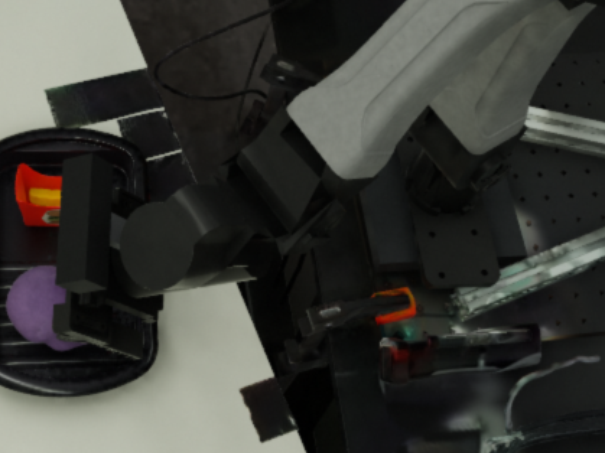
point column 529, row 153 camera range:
1134 millimeters
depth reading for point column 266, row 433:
973 millimeters
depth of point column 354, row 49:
1166 millimeters
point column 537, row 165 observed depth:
1130 millimeters
